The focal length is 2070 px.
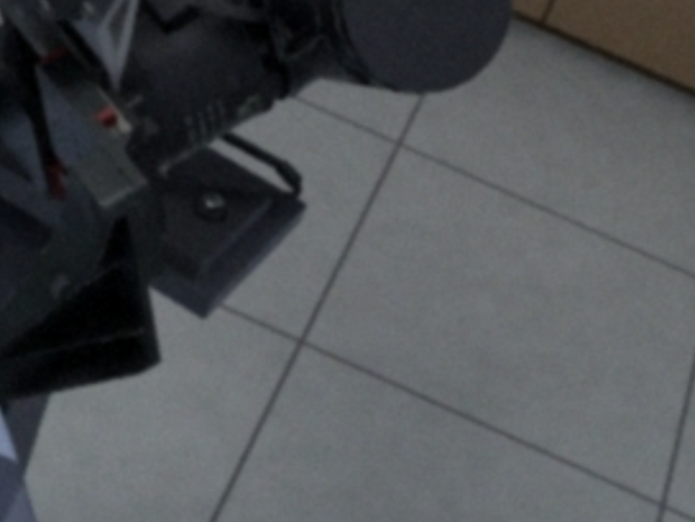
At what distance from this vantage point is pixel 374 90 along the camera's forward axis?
2.489 m

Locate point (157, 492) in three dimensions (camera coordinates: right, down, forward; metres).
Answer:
(-0.174, 0.211, 1.886)

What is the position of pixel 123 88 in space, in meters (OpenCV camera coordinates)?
(-0.069, -0.053, 0.640)

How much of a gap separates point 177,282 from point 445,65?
1.090 ft

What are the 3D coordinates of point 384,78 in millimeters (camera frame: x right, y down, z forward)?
(11, -54, 613)

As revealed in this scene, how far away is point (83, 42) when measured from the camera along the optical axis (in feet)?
2.069

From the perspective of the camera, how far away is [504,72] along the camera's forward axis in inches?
102.86

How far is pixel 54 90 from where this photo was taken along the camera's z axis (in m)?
0.624

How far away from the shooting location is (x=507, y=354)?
219.6 centimetres

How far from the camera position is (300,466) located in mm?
1970

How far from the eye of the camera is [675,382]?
2.252 metres

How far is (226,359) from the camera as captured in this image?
204.9 cm

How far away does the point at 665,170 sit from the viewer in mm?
2563
